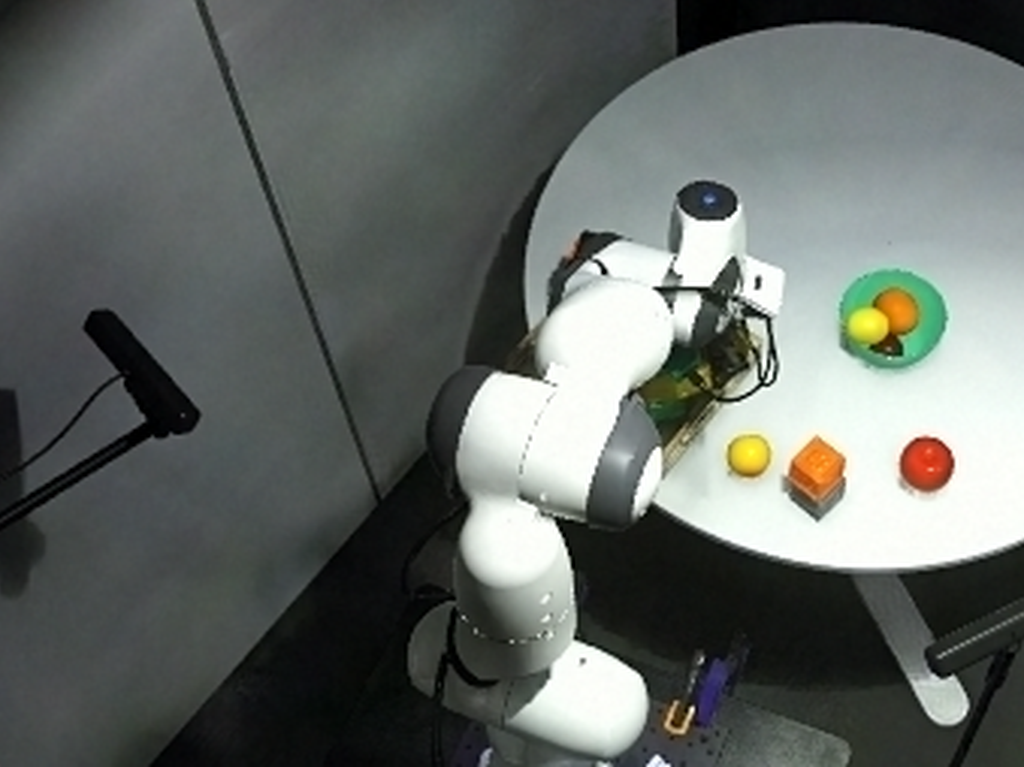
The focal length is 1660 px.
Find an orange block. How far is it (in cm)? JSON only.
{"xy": [814, 472], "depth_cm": 220.0}
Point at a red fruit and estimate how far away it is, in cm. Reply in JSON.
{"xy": [925, 466], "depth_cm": 224.2}
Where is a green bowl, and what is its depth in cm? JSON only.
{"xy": [916, 285], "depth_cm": 241.6}
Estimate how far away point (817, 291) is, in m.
2.492
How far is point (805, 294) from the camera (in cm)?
248.9
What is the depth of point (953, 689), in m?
2.888
